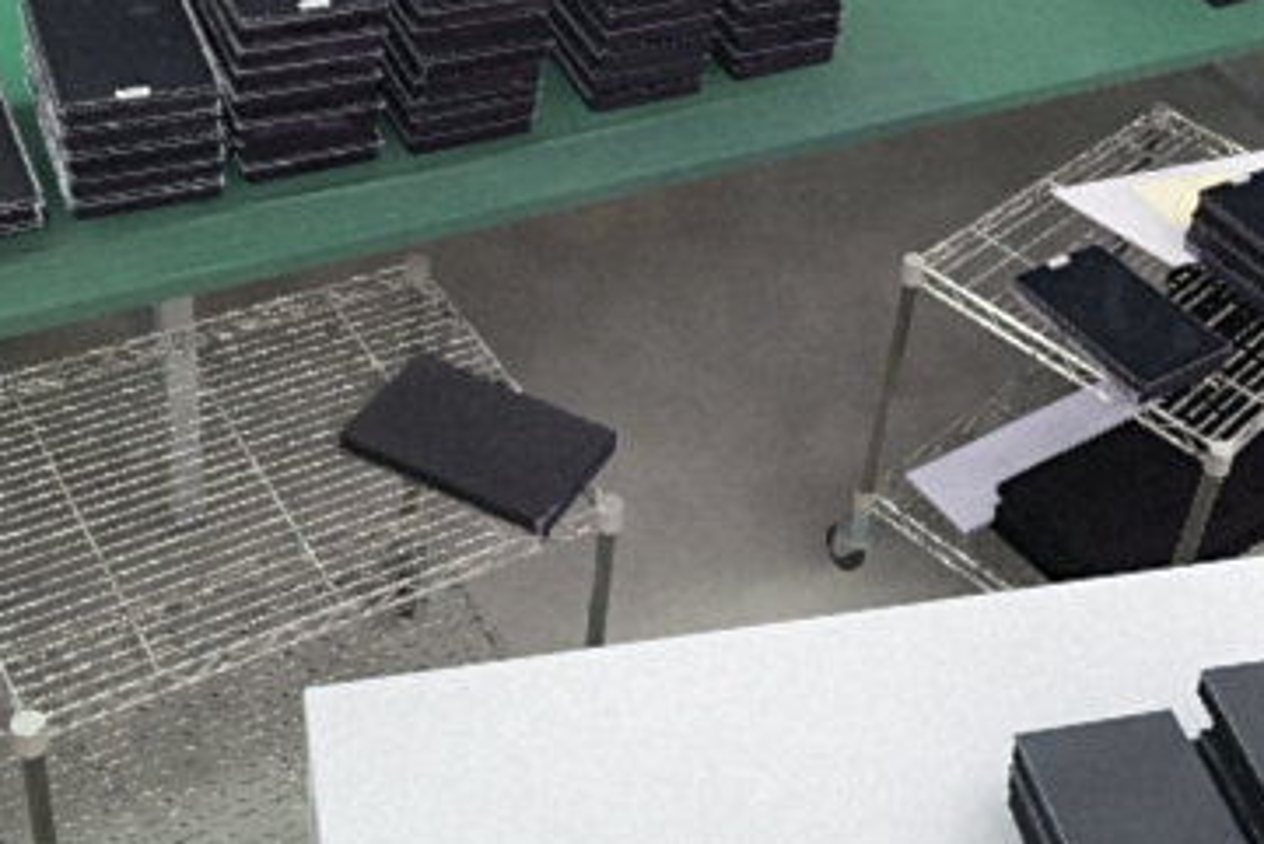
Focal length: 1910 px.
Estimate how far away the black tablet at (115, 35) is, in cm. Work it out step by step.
Actual size ≈ 15.9 cm
Edges: (38, 45), (196, 25)
Apparent size = √((196 − 38)² + (45 − 25)²) = 159 px
Depth = focal length × actual size ÷ apparent size = 1910 × 15.9 ÷ 159 = 191.0 cm
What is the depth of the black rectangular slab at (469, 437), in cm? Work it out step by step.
Actual size ≈ 25.2 cm
Edges: (375, 397), (584, 487)
Apparent size = √((584 − 375)² + (487 − 397)²) = 228 px
Depth = focal length × actual size ÷ apparent size = 1910 × 25.2 ÷ 228 = 211.1 cm
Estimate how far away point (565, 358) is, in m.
3.068
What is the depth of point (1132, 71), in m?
2.638
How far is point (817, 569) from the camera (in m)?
2.770
